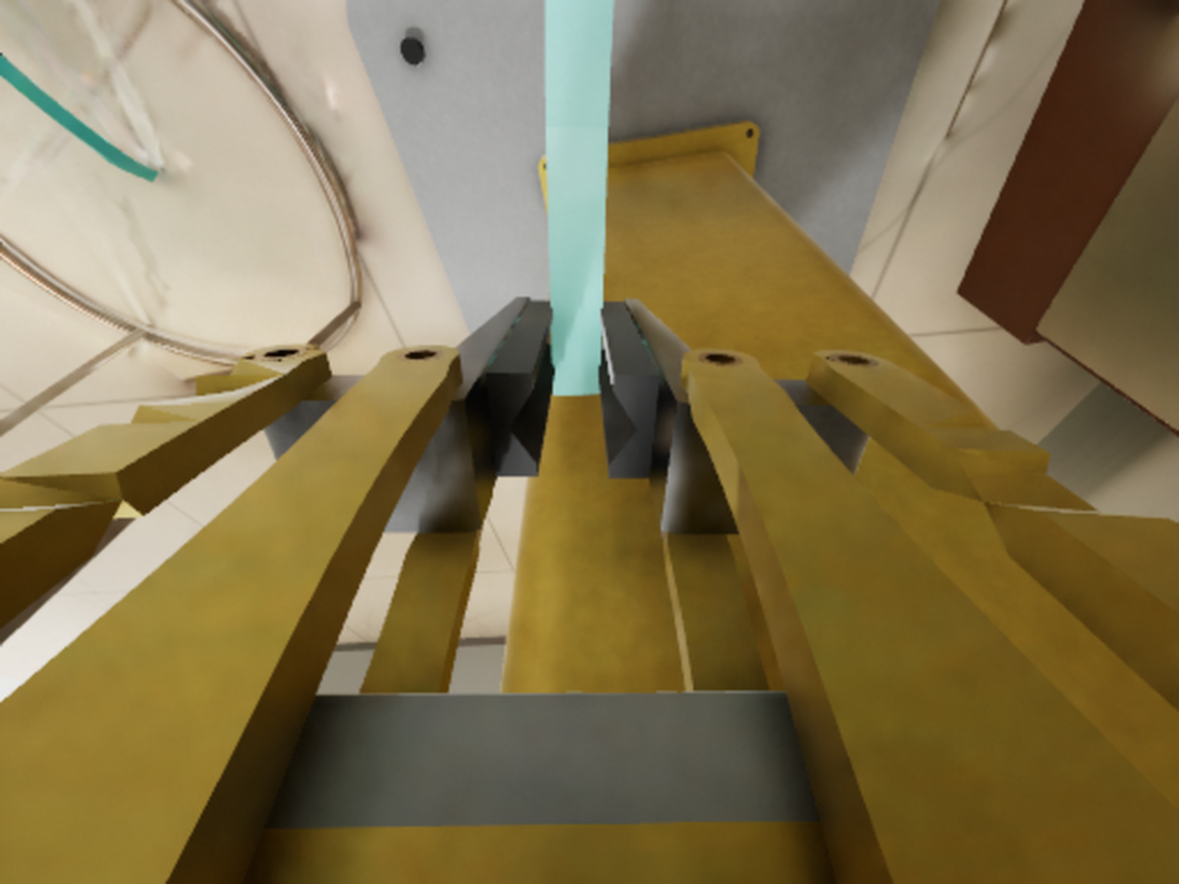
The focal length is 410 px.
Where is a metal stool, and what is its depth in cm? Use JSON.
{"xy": [224, 40], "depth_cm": 33.2}
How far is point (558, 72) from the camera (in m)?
0.093
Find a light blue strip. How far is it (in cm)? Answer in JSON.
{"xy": [579, 104], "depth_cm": 9.6}
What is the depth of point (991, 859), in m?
0.012
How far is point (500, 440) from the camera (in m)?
0.072
